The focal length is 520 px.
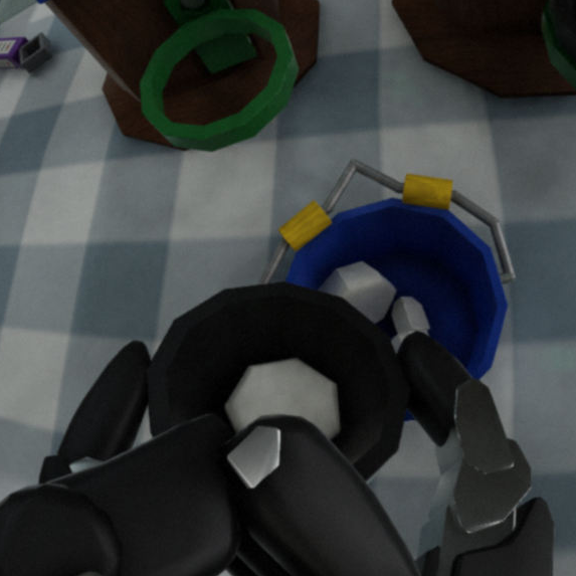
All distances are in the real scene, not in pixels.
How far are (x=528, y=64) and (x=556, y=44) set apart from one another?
0.070 meters

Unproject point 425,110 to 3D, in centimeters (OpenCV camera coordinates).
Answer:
(7.1, -8.7, 24.4)

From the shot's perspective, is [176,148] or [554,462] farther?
[176,148]

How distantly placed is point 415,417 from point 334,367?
1.16 inches

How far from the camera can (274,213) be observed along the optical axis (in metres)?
0.252

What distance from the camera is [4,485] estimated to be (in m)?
0.249

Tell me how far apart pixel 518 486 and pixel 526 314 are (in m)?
0.113

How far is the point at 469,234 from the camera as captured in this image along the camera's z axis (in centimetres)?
17.8

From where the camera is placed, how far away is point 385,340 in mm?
137

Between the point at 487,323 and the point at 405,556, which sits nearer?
the point at 405,556

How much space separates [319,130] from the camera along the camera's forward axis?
0.258 meters

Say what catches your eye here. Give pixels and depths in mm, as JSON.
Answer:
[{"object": "green ring holder", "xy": [212, 31], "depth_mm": 209}]

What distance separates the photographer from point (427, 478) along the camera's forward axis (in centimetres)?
19.9

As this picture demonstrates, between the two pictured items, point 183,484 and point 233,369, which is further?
point 233,369

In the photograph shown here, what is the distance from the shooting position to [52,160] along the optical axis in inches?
12.13

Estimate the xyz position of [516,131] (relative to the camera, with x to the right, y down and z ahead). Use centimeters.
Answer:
(11.2, -7.1, 22.7)

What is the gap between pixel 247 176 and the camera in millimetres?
262

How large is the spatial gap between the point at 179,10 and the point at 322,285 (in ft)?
0.451
